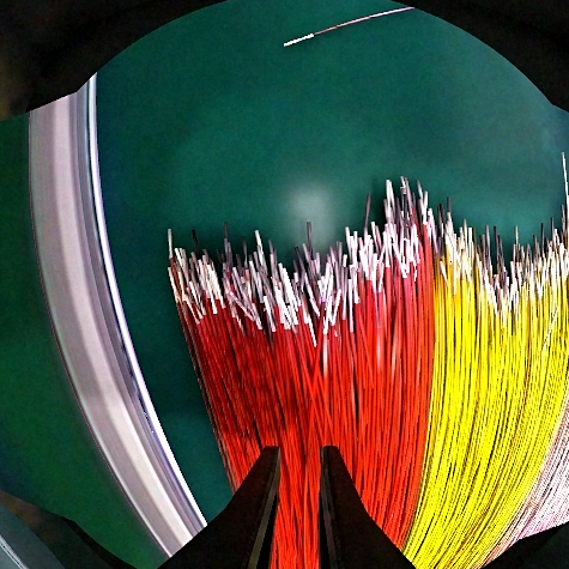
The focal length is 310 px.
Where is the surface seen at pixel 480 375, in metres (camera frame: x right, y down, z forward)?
(0.081, 0.036, 0.105)

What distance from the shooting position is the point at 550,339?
102 mm

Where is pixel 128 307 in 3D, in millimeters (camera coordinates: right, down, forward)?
(-67, 9, 122)

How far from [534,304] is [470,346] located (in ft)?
0.126

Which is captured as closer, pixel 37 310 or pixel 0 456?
pixel 37 310

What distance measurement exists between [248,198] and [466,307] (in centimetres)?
9.2

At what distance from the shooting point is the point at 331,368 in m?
0.108

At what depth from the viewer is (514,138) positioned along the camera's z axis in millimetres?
100

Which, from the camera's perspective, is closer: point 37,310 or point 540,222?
point 540,222

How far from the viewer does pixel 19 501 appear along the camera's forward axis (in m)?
0.008

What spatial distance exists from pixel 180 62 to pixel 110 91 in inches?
1.44

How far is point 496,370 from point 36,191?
22.7 centimetres

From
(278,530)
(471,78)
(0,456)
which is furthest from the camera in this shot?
(0,456)

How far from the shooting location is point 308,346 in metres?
0.105

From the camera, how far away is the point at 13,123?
0.118 metres

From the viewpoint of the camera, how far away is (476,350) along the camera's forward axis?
104 mm

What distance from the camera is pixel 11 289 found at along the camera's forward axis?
12.9 cm

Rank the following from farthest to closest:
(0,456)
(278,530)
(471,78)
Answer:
(0,456), (278,530), (471,78)

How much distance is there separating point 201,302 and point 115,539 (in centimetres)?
21.0

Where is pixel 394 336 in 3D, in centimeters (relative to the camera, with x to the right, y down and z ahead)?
(4.0, 1.8, 10.5)

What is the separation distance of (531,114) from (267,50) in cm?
12.4

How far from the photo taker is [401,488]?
0.115 metres

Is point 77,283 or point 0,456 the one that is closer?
point 77,283
